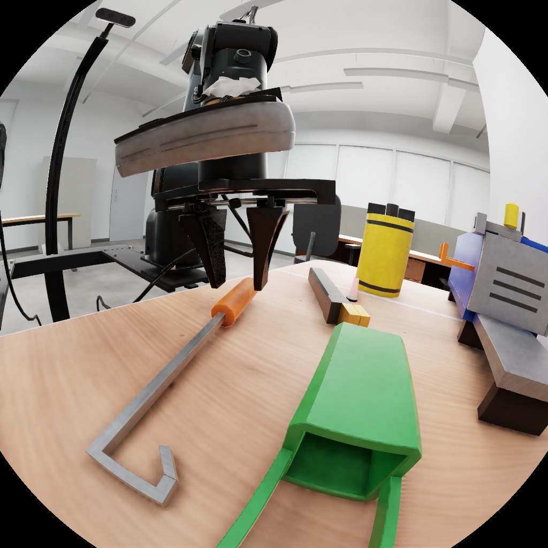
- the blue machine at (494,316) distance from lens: 13.2 centimetres
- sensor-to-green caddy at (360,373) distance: 7.1 centimetres
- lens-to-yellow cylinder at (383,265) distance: 29.9 centimetres
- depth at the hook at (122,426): 6.0 centimetres
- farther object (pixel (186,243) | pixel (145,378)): pixel (186,243)
